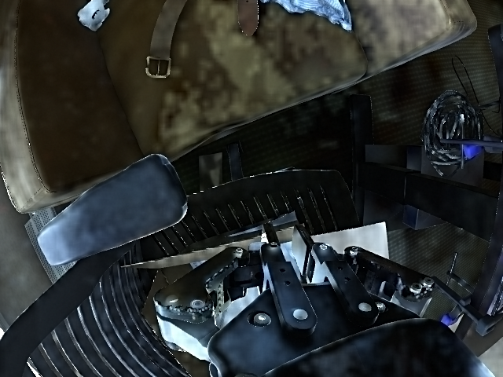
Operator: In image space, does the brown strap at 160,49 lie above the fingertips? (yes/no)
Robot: Yes
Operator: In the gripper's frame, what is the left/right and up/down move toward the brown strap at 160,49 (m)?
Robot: Left by 0.182 metres, up by 0.254 metres
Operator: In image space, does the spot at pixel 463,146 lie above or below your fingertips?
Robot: Above
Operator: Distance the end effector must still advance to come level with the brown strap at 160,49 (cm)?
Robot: 24.9 centimetres
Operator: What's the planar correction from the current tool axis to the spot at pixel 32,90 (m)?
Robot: Left by 0.319 metres, up by 0.164 metres
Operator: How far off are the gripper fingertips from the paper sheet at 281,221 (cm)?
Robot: 20.7 centimetres
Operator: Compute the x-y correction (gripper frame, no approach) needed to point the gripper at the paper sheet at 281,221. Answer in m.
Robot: Right by 0.037 metres, down by 0.060 metres
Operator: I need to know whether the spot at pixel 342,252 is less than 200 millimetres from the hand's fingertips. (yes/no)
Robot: Yes
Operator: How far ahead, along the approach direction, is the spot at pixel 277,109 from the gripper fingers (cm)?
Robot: 34.4 centimetres
